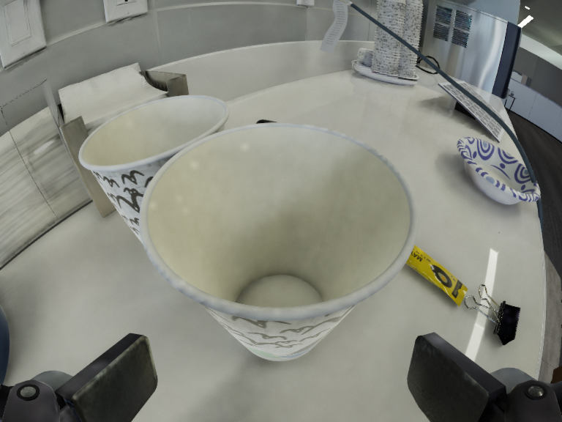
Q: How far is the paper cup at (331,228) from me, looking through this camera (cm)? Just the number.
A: 12.7
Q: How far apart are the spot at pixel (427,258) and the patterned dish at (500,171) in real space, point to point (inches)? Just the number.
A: 10.9
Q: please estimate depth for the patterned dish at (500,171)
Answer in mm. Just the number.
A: 288
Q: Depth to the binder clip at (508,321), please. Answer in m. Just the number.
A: 0.124
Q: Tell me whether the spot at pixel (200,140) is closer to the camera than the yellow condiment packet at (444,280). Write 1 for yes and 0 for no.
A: 1
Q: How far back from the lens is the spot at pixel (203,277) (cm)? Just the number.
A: 10.9
